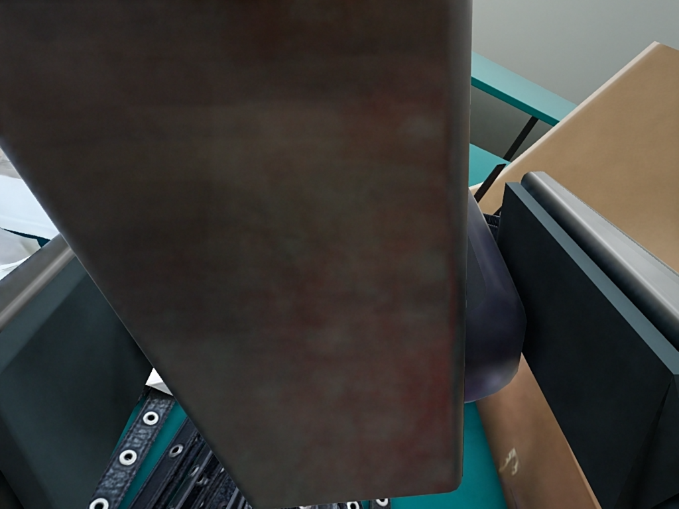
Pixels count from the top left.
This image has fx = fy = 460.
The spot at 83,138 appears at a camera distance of 0.022 meters.
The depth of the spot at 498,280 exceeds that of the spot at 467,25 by 0.043 meters.
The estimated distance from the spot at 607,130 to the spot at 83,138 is 0.610 meters.
